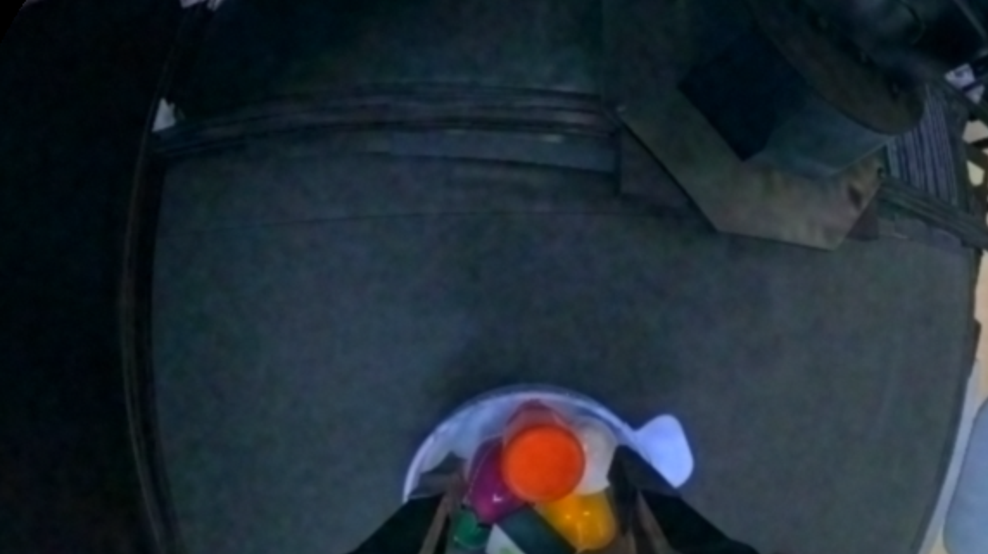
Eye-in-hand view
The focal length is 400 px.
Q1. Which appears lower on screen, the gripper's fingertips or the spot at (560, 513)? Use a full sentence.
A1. In the shot, the spot at (560, 513) appears lower than the gripper's fingertips.

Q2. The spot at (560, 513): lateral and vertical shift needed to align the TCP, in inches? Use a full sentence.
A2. In the wrist camera view, aligning the jaws with the spot at (560, 513) takes a move of 0.5 inches right and 2.3 inches down.

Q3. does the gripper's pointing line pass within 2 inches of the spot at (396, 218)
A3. no

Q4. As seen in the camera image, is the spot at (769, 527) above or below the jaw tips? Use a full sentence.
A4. The spot at (769, 527) appears below the jaw tips in the camera image.

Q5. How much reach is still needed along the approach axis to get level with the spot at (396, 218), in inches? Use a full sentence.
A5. Ignoring sideways offset, the spot at (396, 218) is ahead of the fingertips along the approach axis by 4.2 inches.

